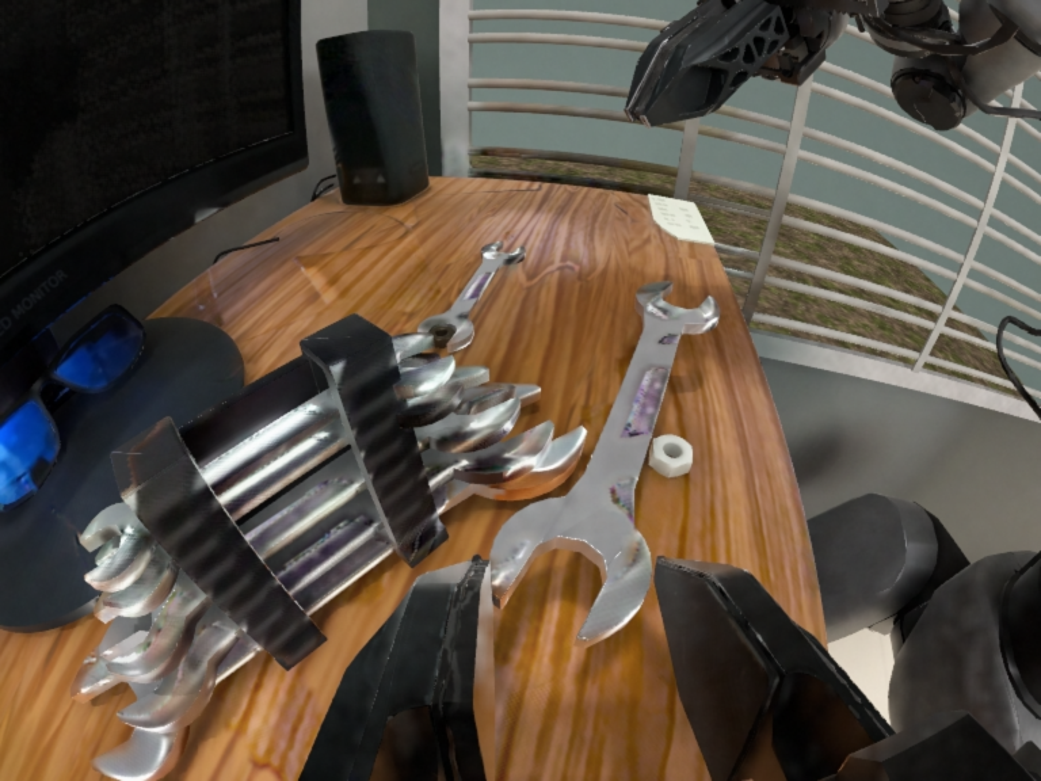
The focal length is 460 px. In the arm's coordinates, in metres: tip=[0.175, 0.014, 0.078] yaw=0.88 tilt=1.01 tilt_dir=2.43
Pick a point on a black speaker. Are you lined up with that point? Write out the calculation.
Black speaker: at (376, 92)
Going straight down, the gripper lands at: (555, 625)
Gap right in the picture ≈ -0.132 m
Gap up in the picture ≈ 0.349 m
Picture right, in the arm's axes = (cos(yaw), sin(yaw)) = (cos(0.88), sin(0.88)) = (0.637, 0.771)
Picture up, in the arm's axes = (-sin(yaw), cos(yaw)) = (-0.771, 0.637)
Move = gap right · picture right + gap up · picture up = -0.132 · (0.637, 0.771) + 0.349 · (-0.771, 0.637) = (-0.353, 0.121) m
New position = tip + move = (0.175, 0.014) + (-0.353, 0.121) = (-0.178, 0.135) m
Length of the move = √((-0.353)² + 0.121²) = 0.373 m
Lined up (within 0.02 m)? 0.373 ≥ 0.02, so no
